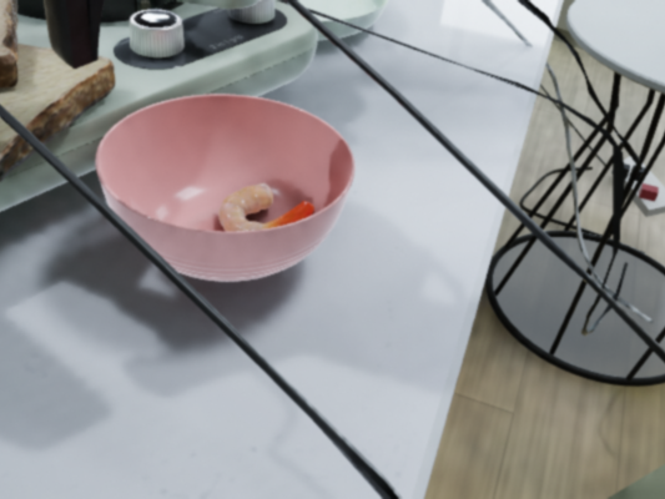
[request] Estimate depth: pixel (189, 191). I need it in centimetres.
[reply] 45.2 centimeters
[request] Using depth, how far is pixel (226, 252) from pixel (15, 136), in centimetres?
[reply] 11.2 centimeters
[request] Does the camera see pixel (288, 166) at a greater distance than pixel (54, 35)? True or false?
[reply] True
